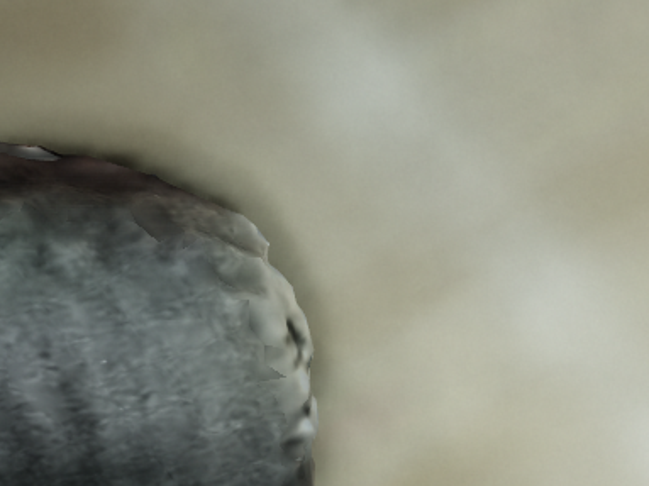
Could you estimate how far point <561, 447> is from the camera in mm? Return JSON. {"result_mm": 144}
Tell me the distance between point <80, 63> and point <487, 112>. In mm, please. Return JSON. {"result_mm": 42}
Point <619, 215> is how far from point <226, 458> in mm? Return JSON. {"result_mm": 53}
Depth estimate for point <487, 112>, please. In mm, please. Return JSON. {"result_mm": 118}
Compute the depth of point <80, 63> in camera coordinates. In mm, please. Return JSON. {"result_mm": 112}
Could you tell me how far apart point <231, 354> and point <561, 447> really are in mm? Return JSON. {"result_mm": 47}
Tell me the distance from the viewpoint to point <226, 458>. In mm, please. Return JSON. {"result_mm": 132}
